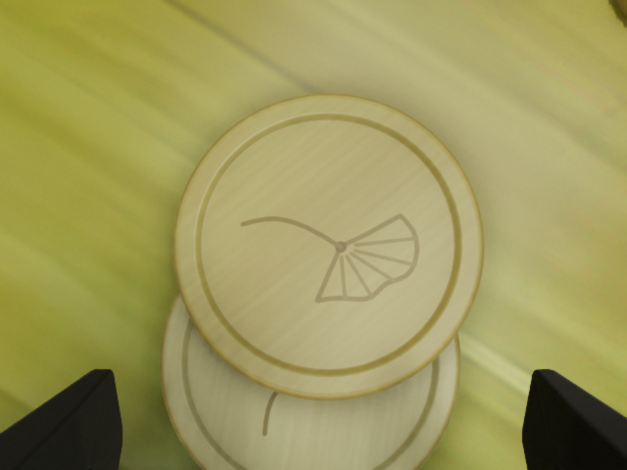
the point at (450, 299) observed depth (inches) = 7.1
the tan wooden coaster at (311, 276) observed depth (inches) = 7.2
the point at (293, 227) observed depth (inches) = 7.3
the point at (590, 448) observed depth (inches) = 3.5
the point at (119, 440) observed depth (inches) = 4.6
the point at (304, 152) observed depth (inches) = 7.4
